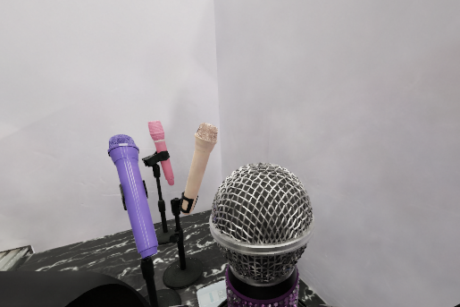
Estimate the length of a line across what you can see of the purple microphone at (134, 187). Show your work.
Physical size ≈ 23.2 cm
Edges: (118, 134), (155, 254)
Size in pixels = √((155 − 118)² + (254 − 134)²) = 126 px
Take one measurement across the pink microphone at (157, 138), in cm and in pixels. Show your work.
Physical size ≈ 10.3 cm
Edges: (154, 120), (160, 152)
Size in pixels = √((160 − 154)² + (152 − 120)²) = 33 px
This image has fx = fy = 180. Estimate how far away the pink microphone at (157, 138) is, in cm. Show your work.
Depth = focal length × physical size / size in pixels = 180 × 10.3 / 33 = 56.2 cm
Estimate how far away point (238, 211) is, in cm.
7.0
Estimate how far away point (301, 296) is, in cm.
46.8
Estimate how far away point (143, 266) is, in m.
0.377
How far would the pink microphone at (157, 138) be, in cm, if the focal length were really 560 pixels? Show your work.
Depth = focal length × physical size / size in pixels = 560 × 10.3 / 33 = 174.8 cm
